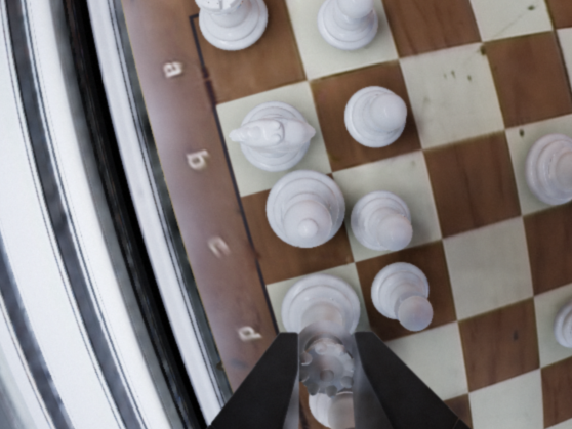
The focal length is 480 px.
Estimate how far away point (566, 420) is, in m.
0.141
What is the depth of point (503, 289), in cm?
13.4
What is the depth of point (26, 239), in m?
0.150
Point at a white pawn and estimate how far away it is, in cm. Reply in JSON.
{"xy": [369, 116], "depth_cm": 11.0}
